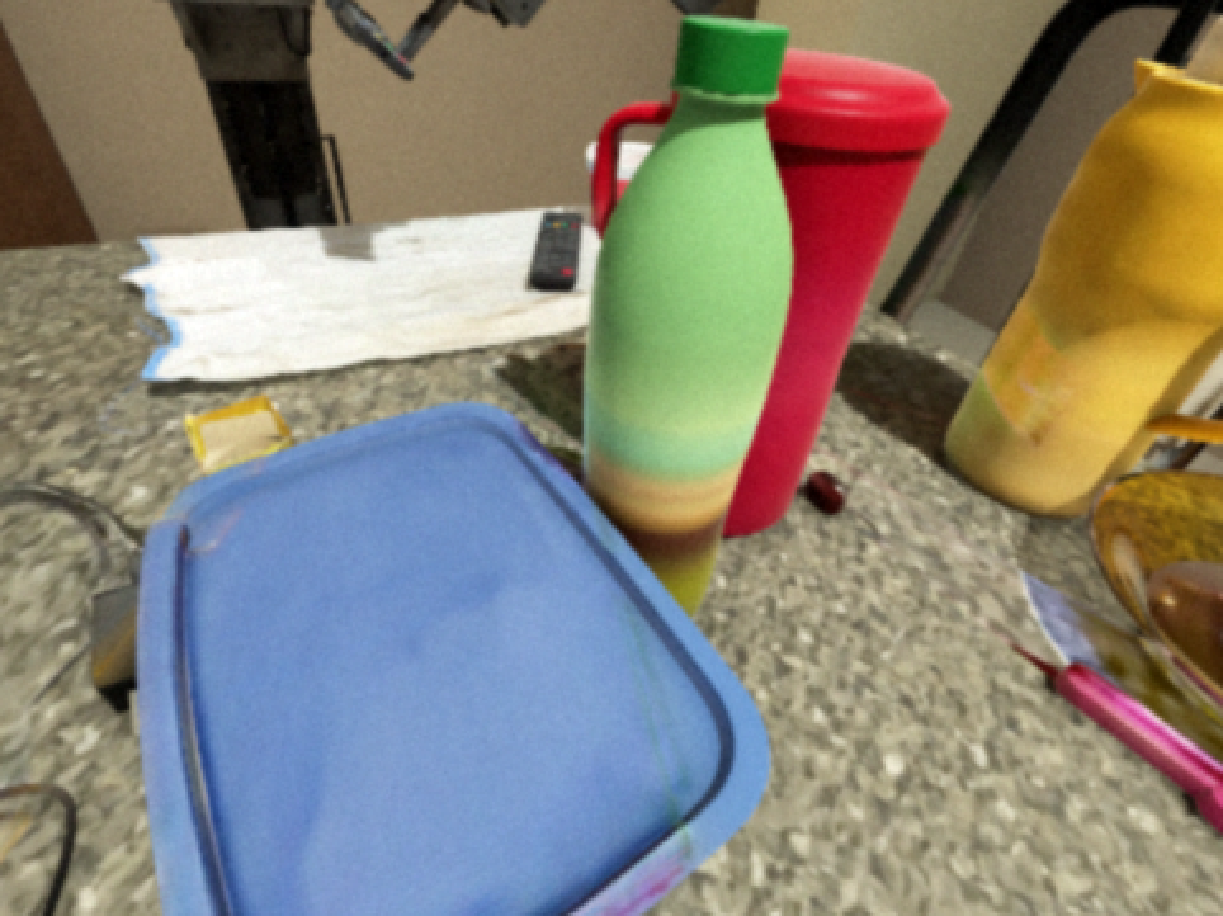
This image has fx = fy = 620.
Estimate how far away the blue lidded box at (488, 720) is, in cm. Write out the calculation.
True size ~ 16.8 cm
Endpoints: (142, 774), (740, 682)
Size in pixels = sqrt((740 - 142)**2 + (774 - 682)**2) = 605 px
Depth = focal length * true size / size in pixels = 620 * 16.8 / 605 = 17.2 cm
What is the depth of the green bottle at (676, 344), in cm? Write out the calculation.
True size ~ 6.5 cm
Endpoints: (588, 329), (776, 361)
Size in pixels = sqrt((776 - 588)**2 + (361 - 329)**2) = 191 px
Depth = focal length * true size / size in pixels = 620 * 6.5 / 191 = 21.1 cm
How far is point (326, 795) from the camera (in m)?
0.17
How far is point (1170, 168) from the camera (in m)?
0.27
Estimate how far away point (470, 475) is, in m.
0.27
